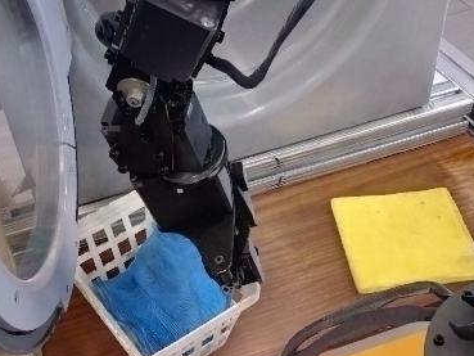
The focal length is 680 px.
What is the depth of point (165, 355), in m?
0.440
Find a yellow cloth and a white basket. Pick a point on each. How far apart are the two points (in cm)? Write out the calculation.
Yellow cloth: pixel (421, 240), depth ≈ 56.1 cm
White basket: pixel (177, 347), depth ≈ 44.4 cm
Gap across the image ≈ 21.0 cm
Depth gap = 56.1 − 44.4 = 11.7 cm
Distance = √(gap across the image² + depth gap²) = √(21.0² + 11.7²) = 24.0 cm
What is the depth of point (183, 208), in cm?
37.9
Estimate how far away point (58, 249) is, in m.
0.419
